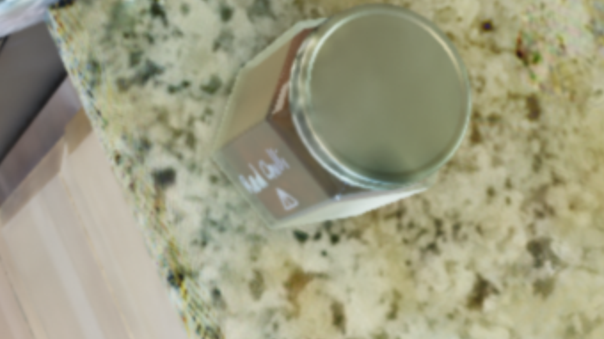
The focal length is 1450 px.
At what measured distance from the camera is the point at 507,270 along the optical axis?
62.5cm

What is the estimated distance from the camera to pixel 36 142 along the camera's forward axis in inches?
35.12

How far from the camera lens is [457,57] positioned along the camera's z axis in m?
0.523

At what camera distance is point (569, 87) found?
0.650 metres

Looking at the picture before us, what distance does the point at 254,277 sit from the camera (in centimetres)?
58.8

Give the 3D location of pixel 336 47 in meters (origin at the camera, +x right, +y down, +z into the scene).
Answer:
(0.012, -0.043, 0.509)

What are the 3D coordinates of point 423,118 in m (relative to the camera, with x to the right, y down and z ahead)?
(0.043, -0.018, 0.515)

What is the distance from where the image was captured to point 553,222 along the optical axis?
636 millimetres

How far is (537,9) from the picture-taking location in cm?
65.1

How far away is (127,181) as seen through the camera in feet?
1.930

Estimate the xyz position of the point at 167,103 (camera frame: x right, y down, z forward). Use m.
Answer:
(-0.055, -0.027, 0.589)

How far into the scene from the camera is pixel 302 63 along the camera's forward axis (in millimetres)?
504
